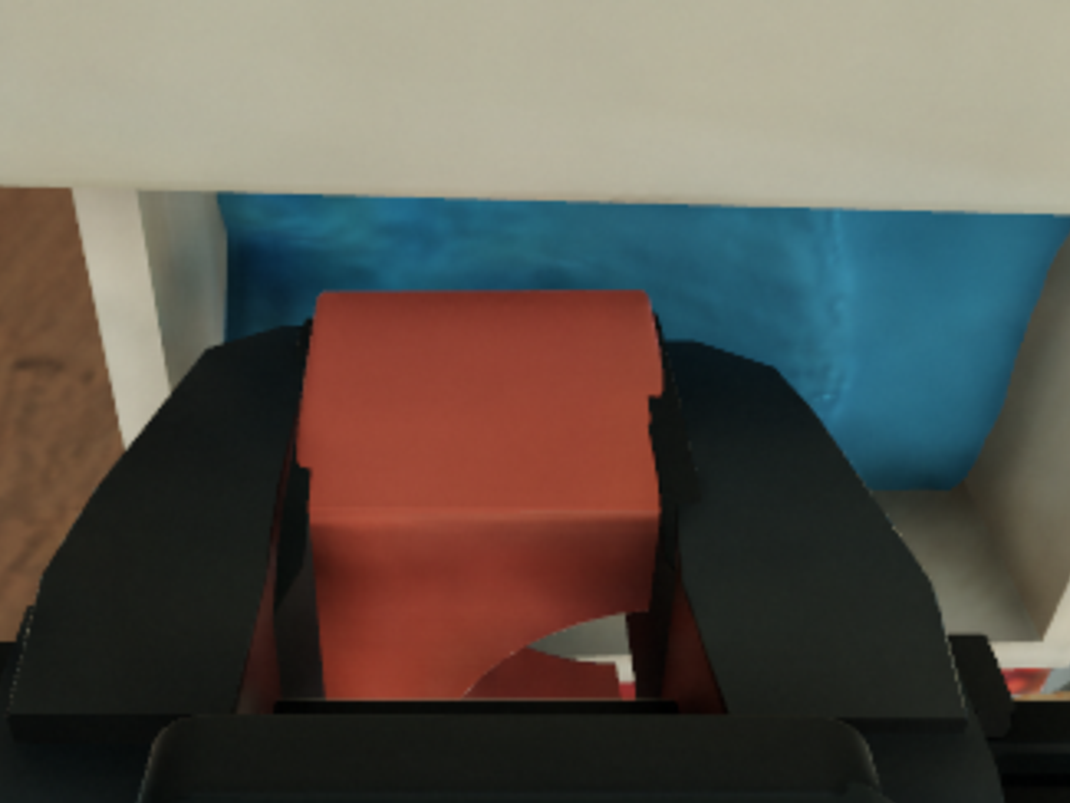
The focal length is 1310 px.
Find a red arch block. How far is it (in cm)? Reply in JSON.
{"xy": [423, 515], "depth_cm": 9.2}
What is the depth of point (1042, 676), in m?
0.169
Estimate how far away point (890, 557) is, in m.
0.086
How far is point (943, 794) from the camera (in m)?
0.072
